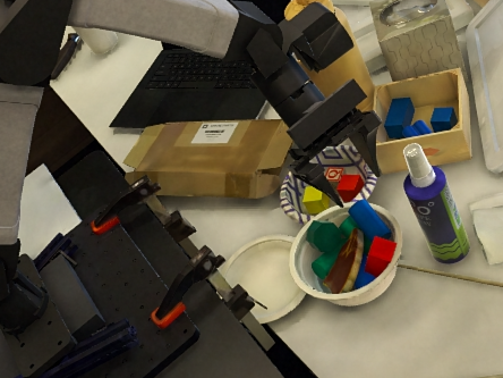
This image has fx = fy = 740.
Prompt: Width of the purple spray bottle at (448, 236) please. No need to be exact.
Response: approx. 0.05 meters

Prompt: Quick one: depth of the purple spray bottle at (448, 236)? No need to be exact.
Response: approx. 0.90 meters

